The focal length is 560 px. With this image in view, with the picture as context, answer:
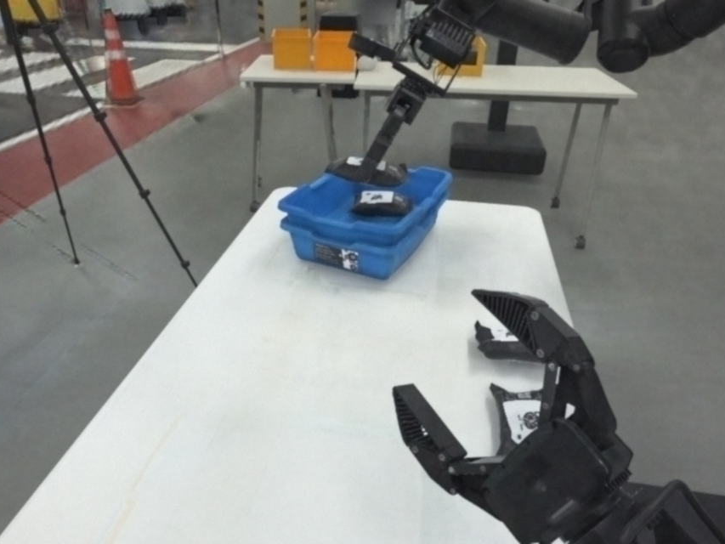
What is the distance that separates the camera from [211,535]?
55.7cm

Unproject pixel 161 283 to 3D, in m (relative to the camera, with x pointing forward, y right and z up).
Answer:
(2.414, -0.873, -0.050)

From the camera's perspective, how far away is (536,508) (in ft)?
1.156

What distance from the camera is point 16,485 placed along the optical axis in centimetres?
148.3

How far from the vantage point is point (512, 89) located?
243.6 cm

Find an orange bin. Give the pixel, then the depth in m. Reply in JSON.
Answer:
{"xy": [291, 42], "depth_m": 2.678}

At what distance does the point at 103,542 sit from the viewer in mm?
545

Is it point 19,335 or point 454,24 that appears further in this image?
point 19,335

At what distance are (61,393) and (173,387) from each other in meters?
1.301

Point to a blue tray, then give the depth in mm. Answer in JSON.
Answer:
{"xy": [369, 261], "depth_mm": 979}

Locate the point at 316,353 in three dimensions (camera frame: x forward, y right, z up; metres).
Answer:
(0.817, -0.067, -0.118)

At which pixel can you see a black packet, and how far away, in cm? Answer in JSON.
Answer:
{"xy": [380, 176], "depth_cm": 93.3}

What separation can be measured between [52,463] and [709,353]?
223.2 centimetres

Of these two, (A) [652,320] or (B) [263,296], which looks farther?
(A) [652,320]

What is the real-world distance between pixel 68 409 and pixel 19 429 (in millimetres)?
141

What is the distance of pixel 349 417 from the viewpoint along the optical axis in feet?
2.317

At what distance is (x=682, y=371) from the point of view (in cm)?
201.9

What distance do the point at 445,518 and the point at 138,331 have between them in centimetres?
178.7

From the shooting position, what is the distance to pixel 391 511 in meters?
0.590

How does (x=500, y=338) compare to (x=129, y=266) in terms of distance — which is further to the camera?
(x=129, y=266)
